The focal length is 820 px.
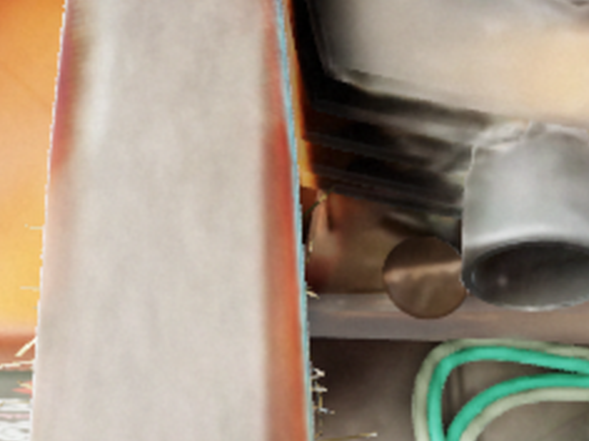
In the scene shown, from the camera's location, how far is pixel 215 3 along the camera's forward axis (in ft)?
0.439

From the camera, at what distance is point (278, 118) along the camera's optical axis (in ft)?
0.415

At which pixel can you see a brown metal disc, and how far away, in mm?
(405, 270), 255 mm

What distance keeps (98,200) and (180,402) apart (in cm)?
3.2

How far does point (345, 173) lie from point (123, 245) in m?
0.103

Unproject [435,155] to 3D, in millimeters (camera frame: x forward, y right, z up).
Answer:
(201, 32, 15)

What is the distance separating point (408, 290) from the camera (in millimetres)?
253

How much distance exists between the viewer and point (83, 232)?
0.114 metres

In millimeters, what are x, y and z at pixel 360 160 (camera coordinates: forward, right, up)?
(210, 16, 15)

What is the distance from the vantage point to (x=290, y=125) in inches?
5.01

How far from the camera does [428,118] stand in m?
0.191

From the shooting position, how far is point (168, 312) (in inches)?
4.34

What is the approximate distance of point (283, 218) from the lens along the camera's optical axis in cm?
11.9
